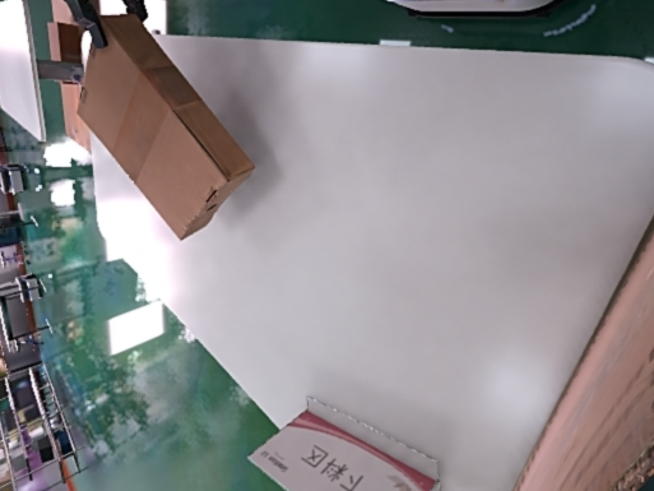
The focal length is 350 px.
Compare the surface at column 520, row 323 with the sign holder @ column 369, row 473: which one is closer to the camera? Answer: the surface at column 520, row 323
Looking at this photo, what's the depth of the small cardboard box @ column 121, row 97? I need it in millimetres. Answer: roughly 403 millimeters
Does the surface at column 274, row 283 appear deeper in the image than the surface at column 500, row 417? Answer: yep
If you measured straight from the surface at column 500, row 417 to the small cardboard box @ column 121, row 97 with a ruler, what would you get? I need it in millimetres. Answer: roughly 545 millimeters
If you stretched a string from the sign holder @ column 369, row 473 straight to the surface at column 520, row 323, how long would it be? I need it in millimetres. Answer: roughly 253 millimeters
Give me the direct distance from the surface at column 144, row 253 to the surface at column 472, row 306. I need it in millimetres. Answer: roughly 800 millimeters
